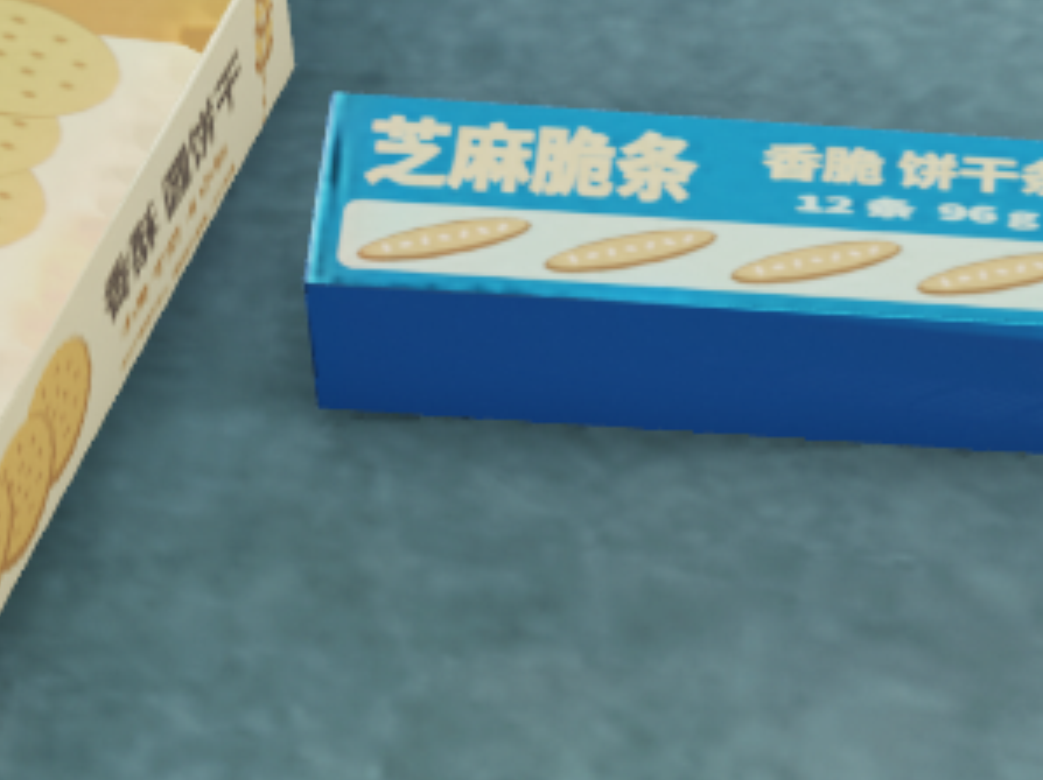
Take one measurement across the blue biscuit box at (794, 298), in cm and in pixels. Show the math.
Actual span ~ 6.7 cm
Edges: (785, 437), (806, 126)
Span in pixels = sqrt((806 - 785)**2 + (437 - 126)**2) = 312 px
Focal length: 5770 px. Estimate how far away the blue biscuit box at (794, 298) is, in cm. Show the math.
Depth = focal length * actual span / span in pixels = 5770 * 6.7 / 312 = 123.9 cm
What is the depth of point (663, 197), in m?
1.23
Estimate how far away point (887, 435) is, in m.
1.25
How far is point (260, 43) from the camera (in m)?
1.29
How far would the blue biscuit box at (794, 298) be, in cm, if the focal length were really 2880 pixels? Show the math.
Depth = focal length * actual span / span in pixels = 2880 * 6.7 / 312 = 61.8 cm
